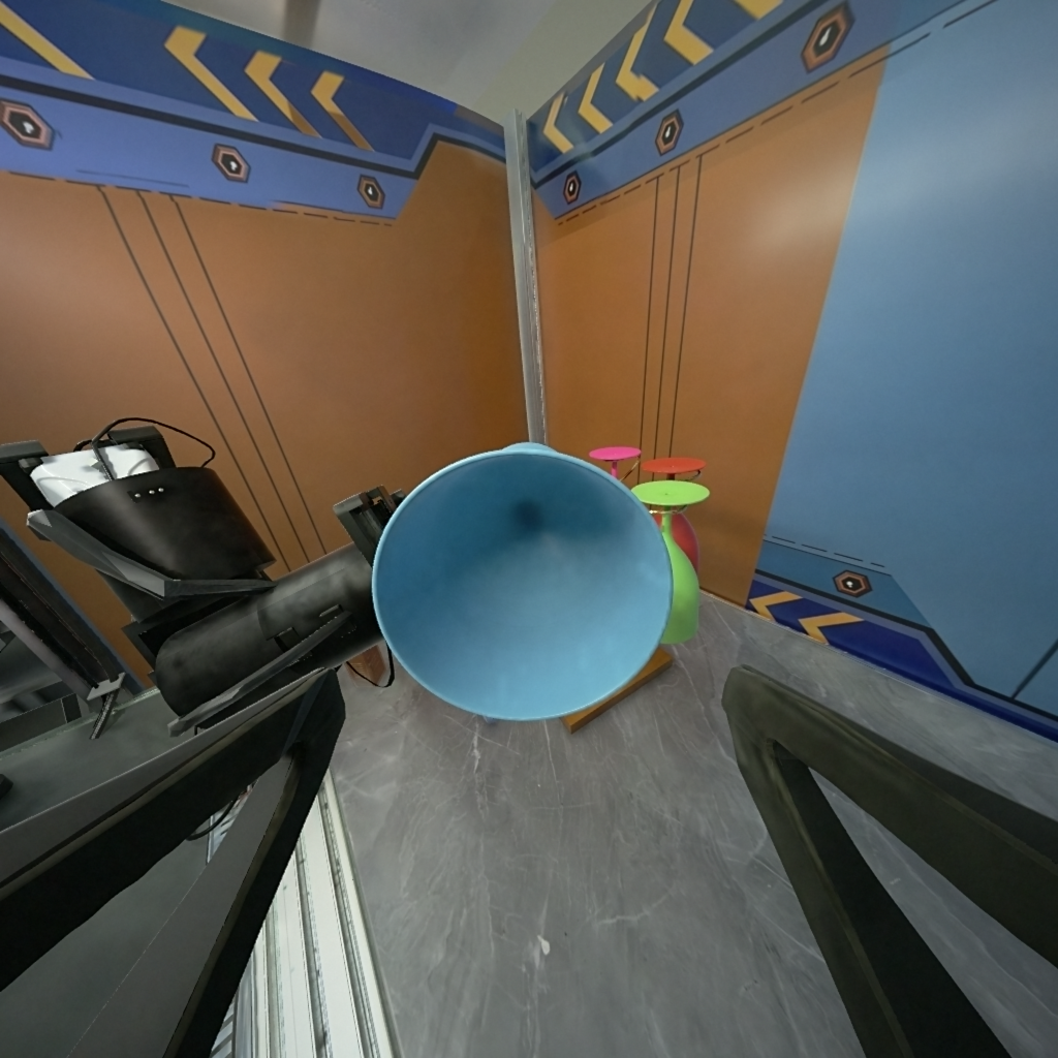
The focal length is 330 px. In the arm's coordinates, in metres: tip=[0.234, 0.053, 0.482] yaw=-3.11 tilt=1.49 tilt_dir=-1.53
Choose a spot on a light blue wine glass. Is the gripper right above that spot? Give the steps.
Light blue wine glass: pixel (551, 603)
Spot straight below the gripper: (575, 1038)
Offset right in the image: about 0.007 m (measured parallel to the ground, though from here the point appears left of the landing spot)
Offset up in the image: about 0.069 m
Image right, in the arm's axes = (cos(yaw), sin(yaw)) = (cos(-3.11), sin(-3.11)) = (-1.000, -0.032)
Image up, in the arm's axes = (-sin(yaw), cos(yaw)) = (0.032, -1.000)
Move = offset right * image right + offset up * image up = 0.007 * (-1.000, -0.032) + 0.069 * (0.032, -1.000) = (-0.005, -0.069) m
Target = tip + move = (0.234, 0.053) + (-0.005, -0.069) = (0.229, -0.016) m
Length of the move = sqrt((-0.005)^2 + (-0.069)^2) = 0.069 m
Lined up (within 0.02 m)? 0.069 >= 0.02, so no
